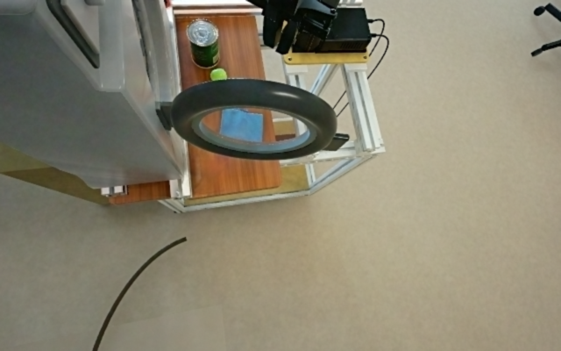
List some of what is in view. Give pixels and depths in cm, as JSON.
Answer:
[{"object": "grey washing machine door", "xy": [196, 117], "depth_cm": 39.0}, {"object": "green tin can", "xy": [210, 53], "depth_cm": 64.6}]

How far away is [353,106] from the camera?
72.4 centimetres

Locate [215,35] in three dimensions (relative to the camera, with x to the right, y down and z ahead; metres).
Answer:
(-0.143, -0.306, 0.626)

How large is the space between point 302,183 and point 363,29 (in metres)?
0.74

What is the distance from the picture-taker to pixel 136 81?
0.29 meters

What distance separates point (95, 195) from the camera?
1068mm

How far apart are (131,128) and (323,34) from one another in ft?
0.78

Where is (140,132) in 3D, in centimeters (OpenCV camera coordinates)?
(-16.5, -5.1, 33.7)

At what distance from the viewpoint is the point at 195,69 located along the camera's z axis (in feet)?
2.25

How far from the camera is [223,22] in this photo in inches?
28.75

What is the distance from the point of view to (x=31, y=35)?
17.8 cm

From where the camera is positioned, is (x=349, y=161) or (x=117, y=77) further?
(x=349, y=161)

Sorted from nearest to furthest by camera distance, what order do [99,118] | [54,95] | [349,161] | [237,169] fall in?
[54,95], [99,118], [237,169], [349,161]

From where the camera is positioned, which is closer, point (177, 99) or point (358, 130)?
point (177, 99)

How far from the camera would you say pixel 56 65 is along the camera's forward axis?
207 mm

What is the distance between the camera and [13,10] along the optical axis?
6.09 inches

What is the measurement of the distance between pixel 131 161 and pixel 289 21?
11.98 inches

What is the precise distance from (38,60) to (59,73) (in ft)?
0.05
